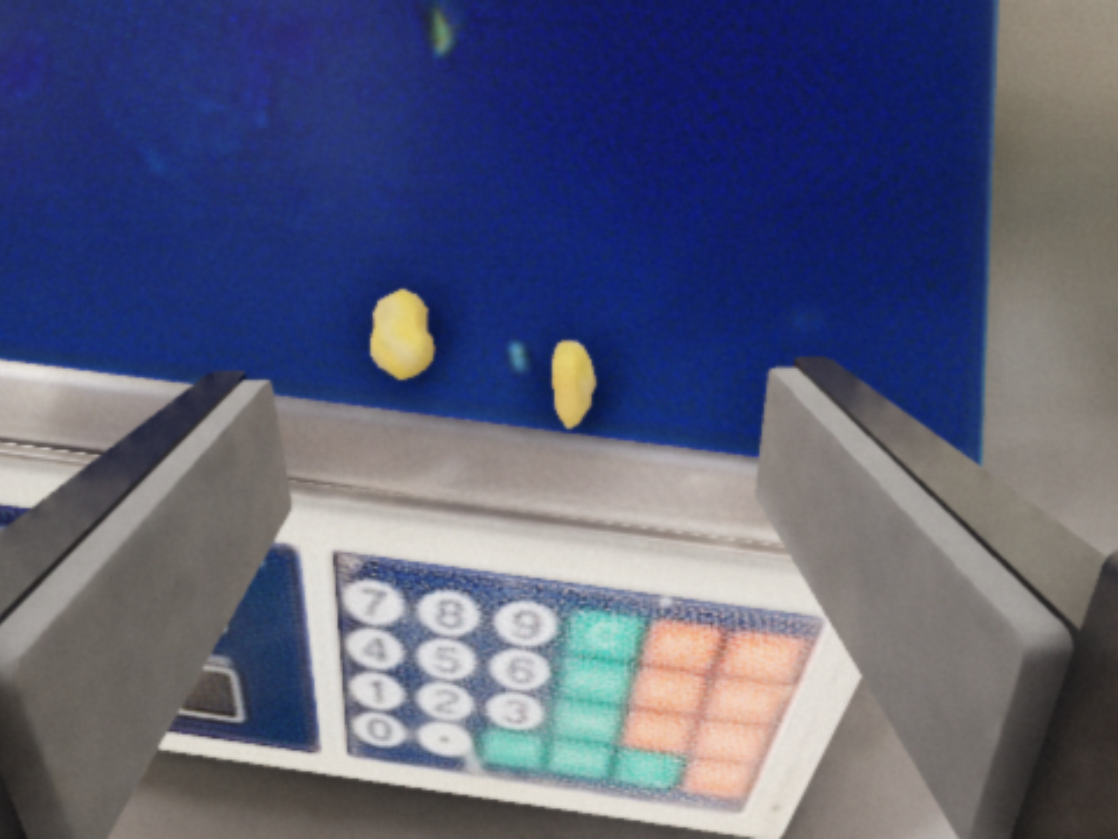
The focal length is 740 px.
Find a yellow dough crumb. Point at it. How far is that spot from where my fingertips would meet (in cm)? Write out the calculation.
Where the fingertips would meet: pixel (522, 439), depth ~ 9.0 cm
Yellow dough crumb: pixel (399, 353), depth ~ 12.6 cm
Ahead = object depth - fingertip depth = 12.6 - 9.0 = 3.6 cm
Right of the fingertips ~ -2.2 cm
Down from the fingertips ~ -1.4 cm
Straight-line distance = sqrt(ahead**2 + right**2 + down**2) = sqrt(3.6**2 + (-2.2)**2 + (-1.4)**2) = 4.4 cm
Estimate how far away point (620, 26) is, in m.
0.141
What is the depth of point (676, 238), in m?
0.134
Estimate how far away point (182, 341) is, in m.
0.133
